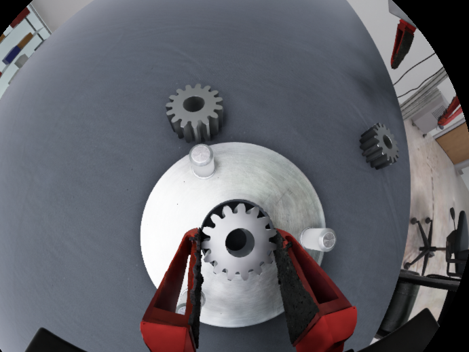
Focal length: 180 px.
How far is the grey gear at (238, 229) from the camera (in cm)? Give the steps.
True size ≈ 3.6 cm
Endpoints: (238, 204), (238, 271)
Size in the image = 271 - 204 = 67 px
Depth = focal length * true size / size in the image = 180 * 3.6 / 67 = 9.7 cm
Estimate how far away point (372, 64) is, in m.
0.167
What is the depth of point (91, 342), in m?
0.108
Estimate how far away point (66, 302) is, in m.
0.116
